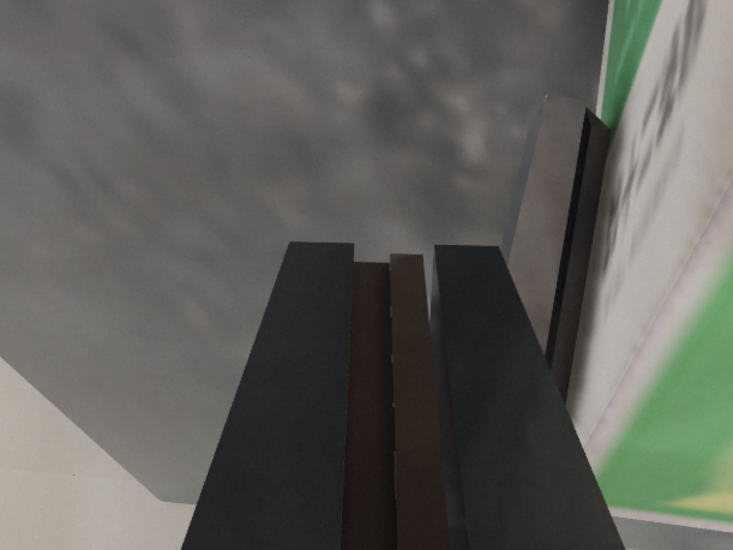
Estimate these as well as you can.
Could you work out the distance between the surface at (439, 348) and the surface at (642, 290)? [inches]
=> 1.2 in
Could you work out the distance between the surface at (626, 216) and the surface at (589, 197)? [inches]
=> 0.6 in
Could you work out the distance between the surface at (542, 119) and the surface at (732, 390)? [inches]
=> 1.5 in
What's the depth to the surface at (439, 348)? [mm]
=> Around 66 mm.
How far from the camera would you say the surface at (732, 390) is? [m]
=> 0.094 m.
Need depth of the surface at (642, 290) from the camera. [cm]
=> It's about 9.1 cm away.
